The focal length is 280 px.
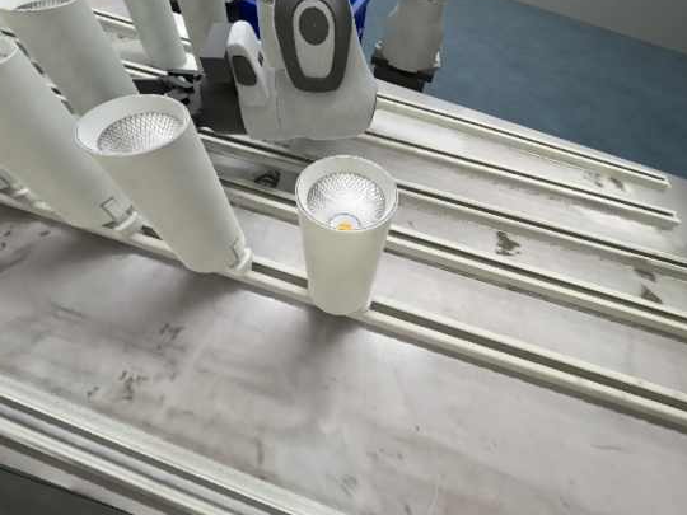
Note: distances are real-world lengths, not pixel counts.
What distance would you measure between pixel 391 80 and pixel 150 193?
2.437ft

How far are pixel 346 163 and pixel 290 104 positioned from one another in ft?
0.650

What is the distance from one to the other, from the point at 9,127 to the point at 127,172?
13.8 cm

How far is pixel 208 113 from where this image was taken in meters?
0.373

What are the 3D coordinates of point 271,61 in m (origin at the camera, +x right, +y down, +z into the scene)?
(-0.132, -0.367, 0.540)

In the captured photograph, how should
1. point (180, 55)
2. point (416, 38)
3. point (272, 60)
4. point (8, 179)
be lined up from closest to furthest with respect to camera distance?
1. point (8, 179)
2. point (272, 60)
3. point (180, 55)
4. point (416, 38)

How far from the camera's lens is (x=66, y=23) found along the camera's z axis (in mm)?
296

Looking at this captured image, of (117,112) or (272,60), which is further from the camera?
(272,60)

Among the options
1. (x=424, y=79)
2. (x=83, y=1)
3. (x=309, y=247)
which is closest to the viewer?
(x=309, y=247)

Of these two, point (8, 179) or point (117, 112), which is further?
point (8, 179)

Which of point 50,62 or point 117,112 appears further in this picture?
point 50,62

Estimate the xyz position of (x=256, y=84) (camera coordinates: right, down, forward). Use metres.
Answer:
(-0.103, -0.209, 0.349)

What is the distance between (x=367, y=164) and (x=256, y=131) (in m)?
0.233

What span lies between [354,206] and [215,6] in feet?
1.687

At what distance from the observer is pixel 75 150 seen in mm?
294

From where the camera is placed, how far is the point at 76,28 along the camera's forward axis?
0.994ft

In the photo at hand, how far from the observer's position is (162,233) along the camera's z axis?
0.276 m

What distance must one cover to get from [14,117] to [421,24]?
0.753 m

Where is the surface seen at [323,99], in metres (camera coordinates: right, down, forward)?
(-0.024, -0.203, 0.367)

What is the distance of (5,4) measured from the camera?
299 mm

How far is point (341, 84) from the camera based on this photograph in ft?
1.180

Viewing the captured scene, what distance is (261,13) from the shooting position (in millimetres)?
486

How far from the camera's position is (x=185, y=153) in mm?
223
